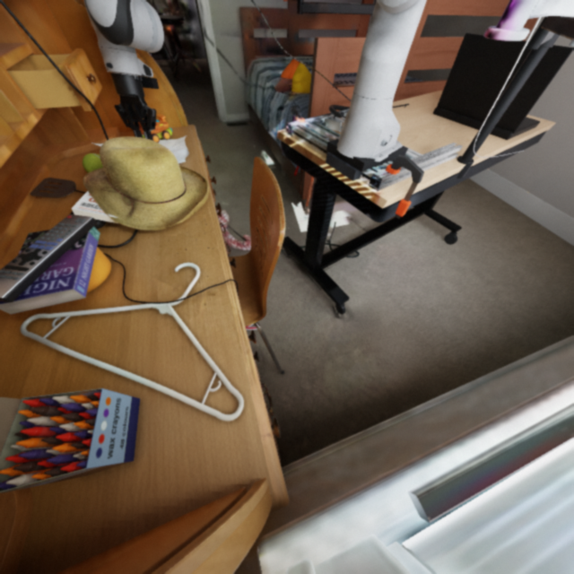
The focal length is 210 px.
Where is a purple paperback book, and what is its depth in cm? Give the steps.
Pixel: (64, 274)
Edge pixels: (48, 268), (73, 300)
Size in pixels = √((73 - 48)² + (300 - 268)²) = 41 px
Actual size ≈ 7.0 cm
Depth = focal length · actual size / size in pixels = 210 · 7.0 / 41 = 35.9 cm
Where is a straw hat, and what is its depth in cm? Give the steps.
Pixel: (131, 191)
Edge pixels: (115, 221), (171, 151)
Size in pixels = √((171 - 115)² + (221 - 151)²) = 90 px
Actual size ≈ 21.6 cm
Depth = focal length · actual size / size in pixels = 210 · 21.6 / 90 = 50.4 cm
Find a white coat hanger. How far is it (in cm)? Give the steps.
Pixel: (103, 365)
Edge pixels: (127, 378), (158, 304)
Size in pixels = √((158 - 127)² + (378 - 304)²) = 80 px
Actual size ≈ 12.9 cm
Depth = focal length · actual size / size in pixels = 210 · 12.9 / 80 = 33.9 cm
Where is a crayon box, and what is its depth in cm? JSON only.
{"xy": [108, 416], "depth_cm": 24.7}
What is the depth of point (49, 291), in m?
0.331
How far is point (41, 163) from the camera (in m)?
0.655
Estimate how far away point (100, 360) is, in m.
0.346
